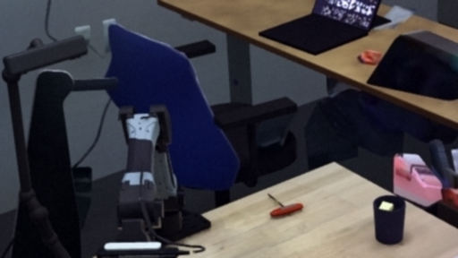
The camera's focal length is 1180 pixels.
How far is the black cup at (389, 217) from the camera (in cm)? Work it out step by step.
Real span ≈ 11.3 cm
Edges: (389, 195), (389, 245)
Span in pixels = 245 - 195 = 50 px
Depth = focal length × real span / span in pixels = 1180 × 11.3 / 50 = 266.7 cm
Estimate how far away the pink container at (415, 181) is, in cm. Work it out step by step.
Real span ≈ 13.1 cm
Edges: (417, 155), (417, 203)
Span in pixels = 203 - 155 = 48 px
Depth = focal length × real span / span in pixels = 1180 × 13.1 / 48 = 322.0 cm
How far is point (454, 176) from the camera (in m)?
3.077
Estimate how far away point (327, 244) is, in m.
2.685
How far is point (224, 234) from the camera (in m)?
2.749
